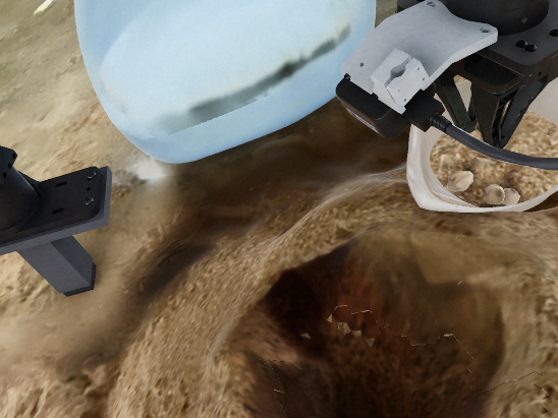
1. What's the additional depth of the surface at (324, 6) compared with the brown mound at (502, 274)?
11.4 inches.
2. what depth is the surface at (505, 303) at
I'd estimate 17.0 inches.
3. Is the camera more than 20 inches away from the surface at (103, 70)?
Yes
